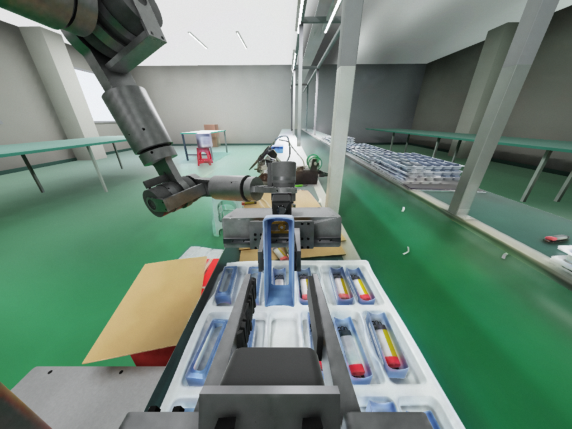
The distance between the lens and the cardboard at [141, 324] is 65.1 centimetres.
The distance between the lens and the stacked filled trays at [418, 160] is 119.0 centimetres.
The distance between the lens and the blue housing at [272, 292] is 19.7 centimetres.
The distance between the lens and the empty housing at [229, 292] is 34.9 centimetres.
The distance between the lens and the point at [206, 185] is 59.1 centimetres.
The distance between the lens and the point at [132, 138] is 49.0 centimetres.
